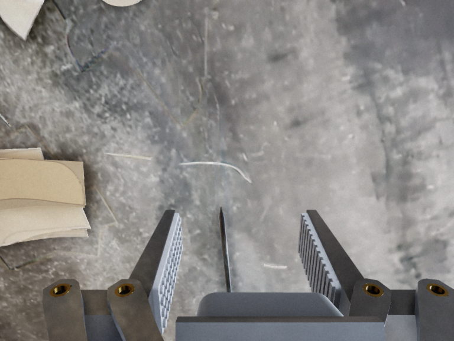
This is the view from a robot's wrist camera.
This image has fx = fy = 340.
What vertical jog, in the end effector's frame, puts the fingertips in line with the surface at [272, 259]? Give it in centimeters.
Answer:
down by 6.7 cm
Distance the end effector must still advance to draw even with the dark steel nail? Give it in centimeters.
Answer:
6.0 cm
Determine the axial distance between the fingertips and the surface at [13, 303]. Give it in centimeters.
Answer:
7.0 cm
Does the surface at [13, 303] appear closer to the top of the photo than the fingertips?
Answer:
no
